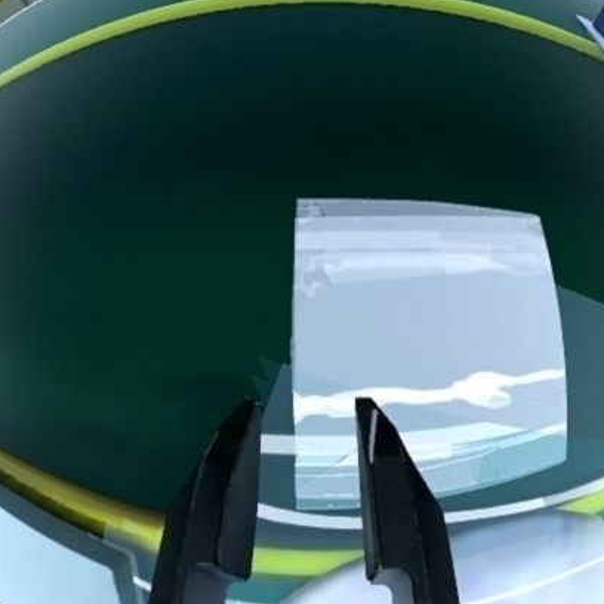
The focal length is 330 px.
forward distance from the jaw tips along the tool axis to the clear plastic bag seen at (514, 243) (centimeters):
6.0
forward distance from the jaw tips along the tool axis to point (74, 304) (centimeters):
4.2
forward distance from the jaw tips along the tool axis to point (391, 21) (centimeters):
20.3
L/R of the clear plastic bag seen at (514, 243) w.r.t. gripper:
right
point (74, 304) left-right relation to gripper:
left
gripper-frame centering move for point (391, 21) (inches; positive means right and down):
[+2.2, -6.0]
